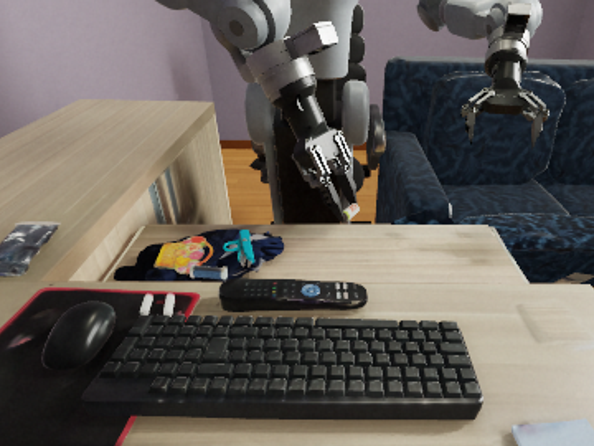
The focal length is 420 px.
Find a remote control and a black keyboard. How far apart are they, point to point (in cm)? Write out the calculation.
Remote control: at (287, 296), depth ≈ 53.3 cm
Black keyboard: at (202, 387), depth ≈ 40.5 cm
Offset in the image plane ≈ 9.9 cm
Depth offset = 53.3 - 40.5 = 12.8 cm
Straight-line distance = √(offset in the image plane² + depth offset²) = √(9.9² + 12.8²) = 16.2 cm
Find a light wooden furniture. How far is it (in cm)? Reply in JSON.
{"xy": [200, 189], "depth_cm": 125.0}
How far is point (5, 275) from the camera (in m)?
0.581
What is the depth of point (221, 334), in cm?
47.1
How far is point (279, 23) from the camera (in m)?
0.537
